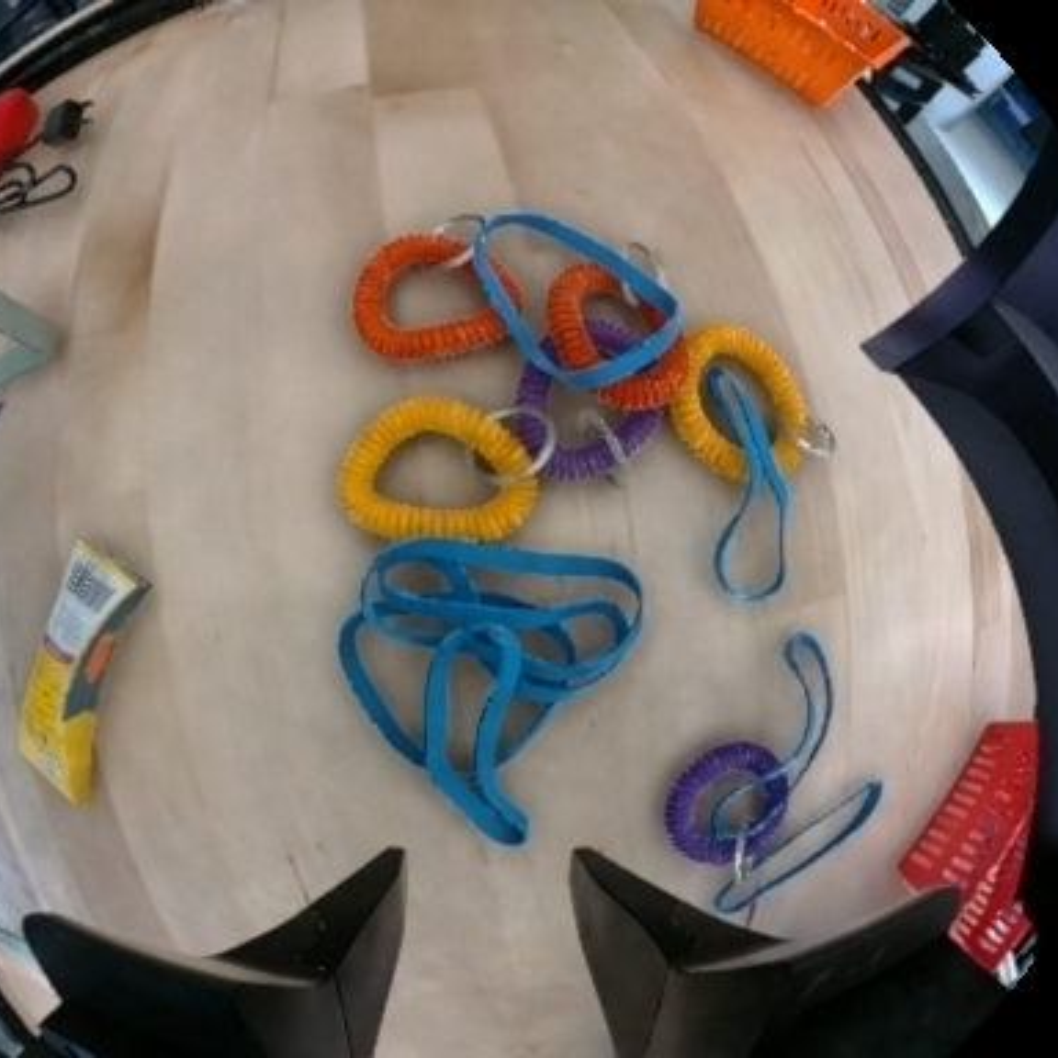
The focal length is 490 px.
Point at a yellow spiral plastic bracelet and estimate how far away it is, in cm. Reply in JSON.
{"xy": [409, 422], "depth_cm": 13.1}
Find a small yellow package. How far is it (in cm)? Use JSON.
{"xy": [75, 648], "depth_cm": 11.6}
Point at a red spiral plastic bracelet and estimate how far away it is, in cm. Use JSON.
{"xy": [365, 329], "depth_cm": 13.4}
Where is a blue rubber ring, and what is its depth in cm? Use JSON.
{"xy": [516, 326], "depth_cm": 13.0}
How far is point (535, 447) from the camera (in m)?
0.132
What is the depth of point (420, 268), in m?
0.145
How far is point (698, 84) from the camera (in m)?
0.154
